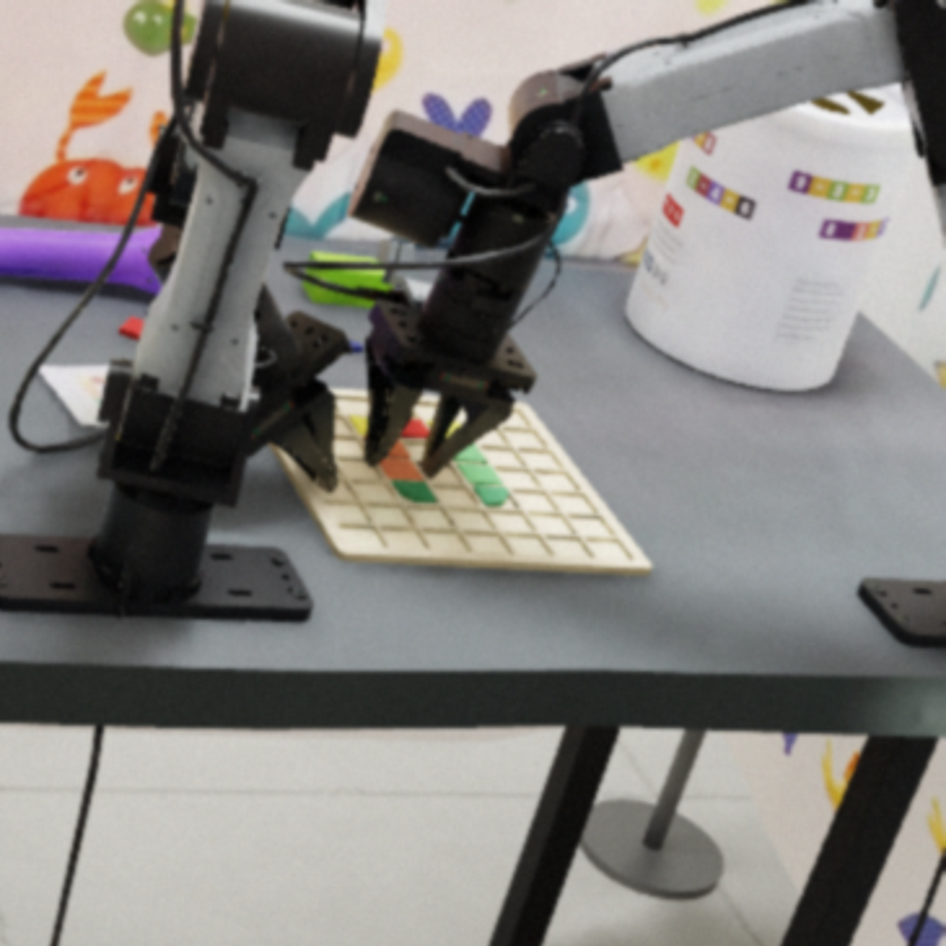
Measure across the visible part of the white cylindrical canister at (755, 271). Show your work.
Real size: about 20.7 cm
Endpoints: (719, 380), (803, 132)
Apparent size = sqrt((803 - 719)^2 + (380 - 132)^2) = 262 px
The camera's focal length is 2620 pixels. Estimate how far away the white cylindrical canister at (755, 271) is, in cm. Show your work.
Depth = focal length * real size / apparent size = 2620 * 20.7 / 262 = 207.0 cm
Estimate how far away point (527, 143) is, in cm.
161.3
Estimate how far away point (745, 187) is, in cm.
197.7
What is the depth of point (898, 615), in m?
1.737
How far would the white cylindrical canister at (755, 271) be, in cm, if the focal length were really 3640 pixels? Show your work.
Depth = focal length * real size / apparent size = 3640 * 20.7 / 262 = 287.6 cm
